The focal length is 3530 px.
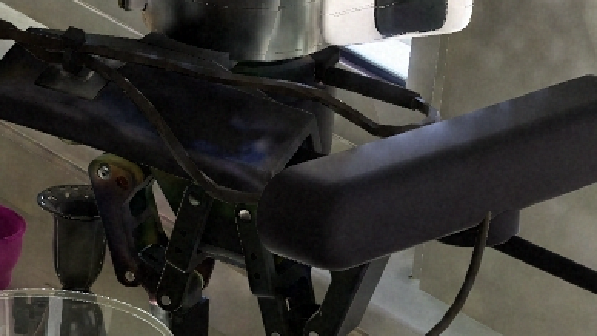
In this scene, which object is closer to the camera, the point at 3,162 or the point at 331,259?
the point at 331,259

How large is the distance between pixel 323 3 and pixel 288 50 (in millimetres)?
23

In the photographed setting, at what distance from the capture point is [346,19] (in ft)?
4.59

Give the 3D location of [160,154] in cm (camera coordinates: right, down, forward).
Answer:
(-5.3, -0.5, 135.4)

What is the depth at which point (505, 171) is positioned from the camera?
1184mm

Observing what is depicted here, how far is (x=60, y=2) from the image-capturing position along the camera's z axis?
6.032 feet

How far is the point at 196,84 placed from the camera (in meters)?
1.36

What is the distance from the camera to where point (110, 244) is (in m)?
1.50

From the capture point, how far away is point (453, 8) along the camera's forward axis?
1.42 m

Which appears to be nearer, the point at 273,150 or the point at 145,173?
the point at 273,150

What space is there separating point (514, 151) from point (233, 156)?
0.579 feet

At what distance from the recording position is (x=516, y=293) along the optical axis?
1502mm

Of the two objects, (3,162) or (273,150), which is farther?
(3,162)

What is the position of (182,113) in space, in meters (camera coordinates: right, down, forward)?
(-0.045, -0.021, 1.353)

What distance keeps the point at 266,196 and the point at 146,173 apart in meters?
0.34

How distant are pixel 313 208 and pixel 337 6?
273 mm

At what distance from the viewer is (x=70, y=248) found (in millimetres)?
1562
